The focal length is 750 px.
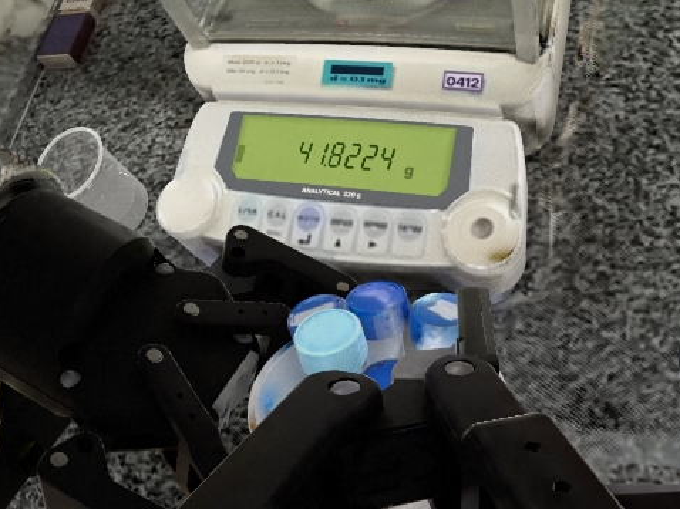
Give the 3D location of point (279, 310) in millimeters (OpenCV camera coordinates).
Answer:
(-23, 21, 279)

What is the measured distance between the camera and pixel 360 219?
396 mm

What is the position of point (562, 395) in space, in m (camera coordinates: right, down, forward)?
(0.118, 0.076, 0.384)

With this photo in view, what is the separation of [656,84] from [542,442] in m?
0.410

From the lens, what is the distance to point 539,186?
434 millimetres

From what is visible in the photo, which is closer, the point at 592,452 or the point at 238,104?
the point at 592,452

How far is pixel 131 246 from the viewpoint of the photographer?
0.858 feet

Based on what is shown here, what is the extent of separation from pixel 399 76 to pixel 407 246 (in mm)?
92

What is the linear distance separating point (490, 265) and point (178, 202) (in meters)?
0.183

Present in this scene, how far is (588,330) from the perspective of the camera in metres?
0.393

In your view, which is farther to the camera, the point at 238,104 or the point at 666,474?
the point at 238,104

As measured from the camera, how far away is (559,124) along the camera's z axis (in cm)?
44.6

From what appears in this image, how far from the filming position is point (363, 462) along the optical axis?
11.4cm

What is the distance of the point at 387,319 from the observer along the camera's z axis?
0.818 feet

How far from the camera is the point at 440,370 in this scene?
0.119m

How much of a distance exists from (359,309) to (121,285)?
0.086 m

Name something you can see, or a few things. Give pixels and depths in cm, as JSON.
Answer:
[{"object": "small rectangular box", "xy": [74, 33], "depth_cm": 58.1}]
